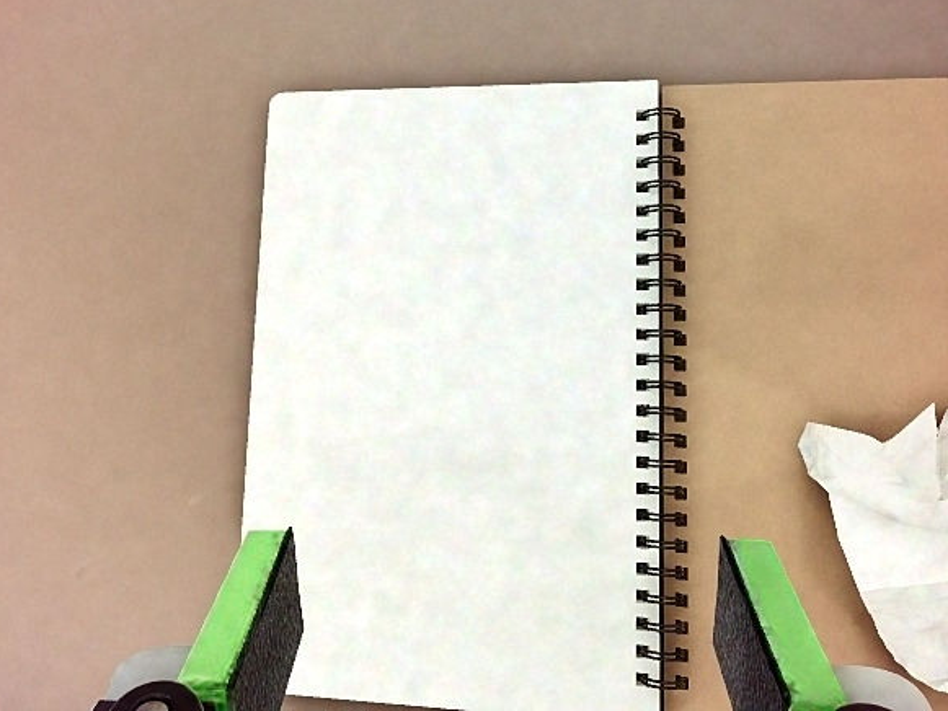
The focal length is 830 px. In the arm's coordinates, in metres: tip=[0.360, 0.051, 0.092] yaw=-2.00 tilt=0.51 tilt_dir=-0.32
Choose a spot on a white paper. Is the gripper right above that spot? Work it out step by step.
White paper: pixel (452, 581)
Where the gripper would land: (527, 504)
Offset right in the picture: about -0.025 m
Offset up in the picture: about -0.026 m
Picture right, in the arm's axes = (cos(yaw), sin(yaw)) = (cos(-2.00), sin(-2.00)) = (-0.416, -0.909)
Picture up, in the arm's axes = (-sin(yaw), cos(yaw)) = (0.909, -0.416)
Move = offset right * picture right + offset up * picture up = -0.025 * (-0.416, -0.909) + (-0.026) * (0.909, -0.416) = (-0.013, 0.034) m
Target = tip + move = (0.360, 0.051) + (-0.013, 0.034) = (0.347, 0.085) m
Distance to move = sqrt((-0.013)^2 + 0.034^2) = 0.036 m
Lined up (within 0.02 m)? 0.036 >= 0.02, so no
